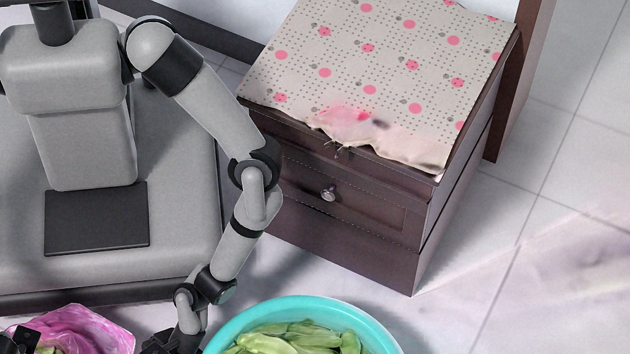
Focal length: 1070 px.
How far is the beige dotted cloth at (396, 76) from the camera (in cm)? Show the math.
Actual size ≈ 39.5 cm
Edge pixels: (284, 20), (469, 112)
Size in the image = √((469 − 284)² + (112 − 20)²) = 207 px
Depth = focal length × actual size ÷ size in the image = 1070 × 39.5 ÷ 207 = 204.2 cm
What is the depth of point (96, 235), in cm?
203.4
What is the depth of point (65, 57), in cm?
173.1
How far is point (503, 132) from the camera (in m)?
2.30
